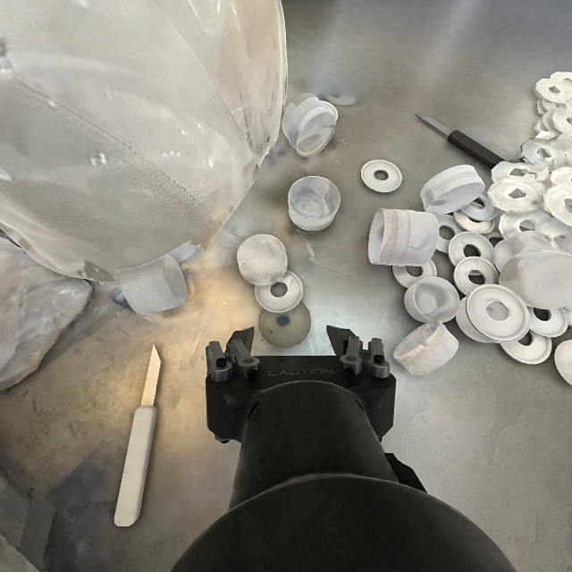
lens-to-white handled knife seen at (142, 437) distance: 0.212m
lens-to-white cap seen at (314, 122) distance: 0.331m
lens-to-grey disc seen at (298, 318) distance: 0.254m
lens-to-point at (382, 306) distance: 0.263m
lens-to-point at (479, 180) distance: 0.248m
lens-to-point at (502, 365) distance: 0.245m
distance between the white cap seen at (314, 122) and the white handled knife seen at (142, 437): 0.422m
